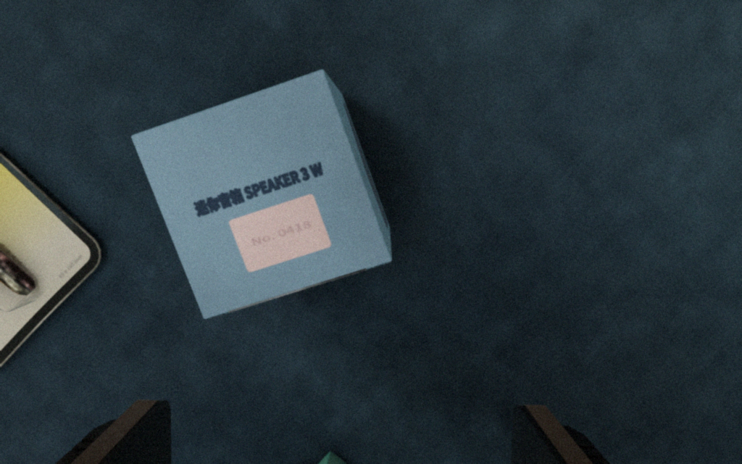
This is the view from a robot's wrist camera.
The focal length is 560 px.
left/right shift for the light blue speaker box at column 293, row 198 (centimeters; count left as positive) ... 1.9
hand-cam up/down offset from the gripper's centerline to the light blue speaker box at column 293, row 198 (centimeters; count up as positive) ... 5.9
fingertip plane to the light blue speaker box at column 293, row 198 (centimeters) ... 5.3
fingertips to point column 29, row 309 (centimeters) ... 21.6
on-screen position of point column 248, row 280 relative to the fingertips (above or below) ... above
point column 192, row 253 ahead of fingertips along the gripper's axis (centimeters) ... 5.6
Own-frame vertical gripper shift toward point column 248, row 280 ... up
